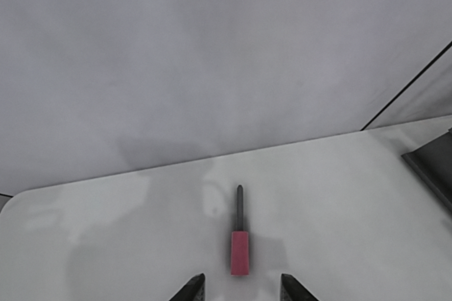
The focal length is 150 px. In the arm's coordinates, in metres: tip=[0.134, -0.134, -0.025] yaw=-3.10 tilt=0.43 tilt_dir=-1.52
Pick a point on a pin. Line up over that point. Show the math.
Pin: at (236, 247)
Where the gripper would land: (242, 276)
Offset right in the picture ≈ -0.004 m
Offset up in the picture ≈ 0.019 m
Picture right, in the arm's axes = (cos(yaw), sin(yaw)) = (cos(-3.10), sin(-3.10)) = (-0.999, -0.042)
Picture up, in the arm's axes = (-sin(yaw), cos(yaw)) = (0.042, -0.999)
Move = offset right × picture right + offset up × picture up = -0.004 × (-0.999, -0.042) + 0.019 × (0.042, -0.999) = (0.005, -0.019) m
Goal = tip + move = (0.134, -0.134) + (0.005, -0.019) = (0.139, -0.153) m
Distance to move = √(0.005² + (-0.019)²) = 0.01965 m
Lined up before the move (within 0.02 m)? 0.01965 < 0.02, so yes
